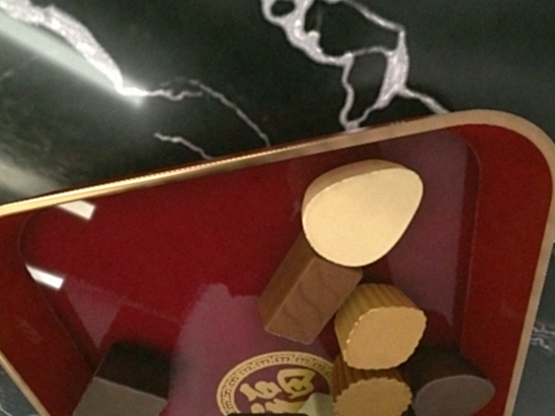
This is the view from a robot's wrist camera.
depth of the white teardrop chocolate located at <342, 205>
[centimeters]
roughly 9.4 cm
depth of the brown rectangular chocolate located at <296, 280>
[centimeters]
roughly 10.7 cm
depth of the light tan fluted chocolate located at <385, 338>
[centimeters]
roughly 11.5 cm
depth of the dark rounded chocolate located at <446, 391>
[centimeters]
roughly 13.1 cm
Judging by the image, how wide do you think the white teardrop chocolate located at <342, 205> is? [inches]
roughly 1.1 in
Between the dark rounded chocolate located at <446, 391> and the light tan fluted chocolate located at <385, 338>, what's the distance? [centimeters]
roughly 4.2 cm
